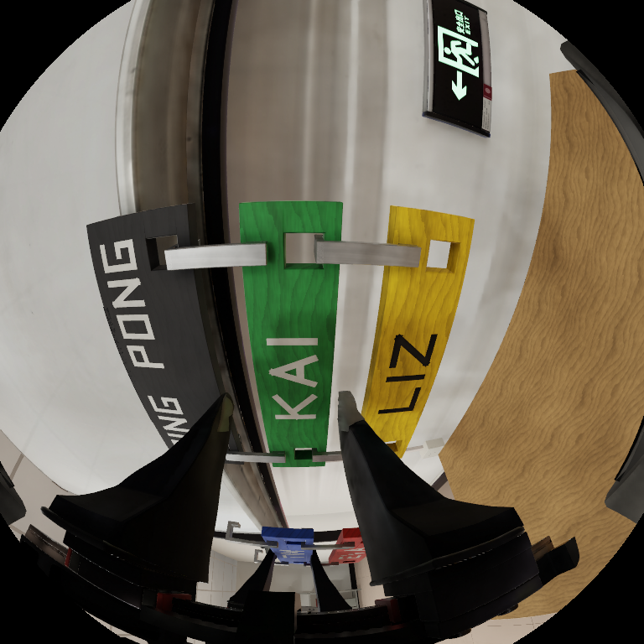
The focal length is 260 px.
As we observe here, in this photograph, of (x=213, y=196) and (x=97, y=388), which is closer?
(x=213, y=196)

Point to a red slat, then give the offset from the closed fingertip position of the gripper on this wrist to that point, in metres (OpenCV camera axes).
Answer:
[340,554], offset (0.033, 0.182, 0.066)

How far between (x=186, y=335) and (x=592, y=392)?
0.32m

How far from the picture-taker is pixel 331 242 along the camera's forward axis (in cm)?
8.5

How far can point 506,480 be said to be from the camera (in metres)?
0.24

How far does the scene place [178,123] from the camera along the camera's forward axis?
103 millimetres

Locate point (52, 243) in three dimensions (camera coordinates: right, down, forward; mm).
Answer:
(-259, -75, 141)

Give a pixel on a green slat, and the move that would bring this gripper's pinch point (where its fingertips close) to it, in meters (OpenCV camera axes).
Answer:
[301, 327], offset (0.008, -0.032, 0.000)

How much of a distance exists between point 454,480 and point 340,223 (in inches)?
18.99

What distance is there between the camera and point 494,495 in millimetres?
252

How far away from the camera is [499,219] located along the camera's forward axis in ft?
1.60

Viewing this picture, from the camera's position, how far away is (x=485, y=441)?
0.30m

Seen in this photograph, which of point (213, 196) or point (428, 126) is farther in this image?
point (428, 126)

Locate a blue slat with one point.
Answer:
(281,546)

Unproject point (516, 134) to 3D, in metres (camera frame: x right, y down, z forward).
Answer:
(0.463, -0.446, 0.370)

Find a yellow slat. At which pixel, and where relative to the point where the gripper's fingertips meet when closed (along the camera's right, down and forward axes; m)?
(419,293), offset (0.057, -0.046, -0.003)

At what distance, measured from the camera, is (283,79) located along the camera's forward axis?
0.32m

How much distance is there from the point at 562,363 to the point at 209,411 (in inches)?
12.16

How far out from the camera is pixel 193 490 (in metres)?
0.06

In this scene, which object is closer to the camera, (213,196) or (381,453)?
(381,453)

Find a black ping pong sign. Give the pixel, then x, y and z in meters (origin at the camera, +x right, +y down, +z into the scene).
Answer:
(157, 360), at (-0.081, 0.019, 0.108)

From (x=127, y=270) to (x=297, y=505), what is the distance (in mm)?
1620
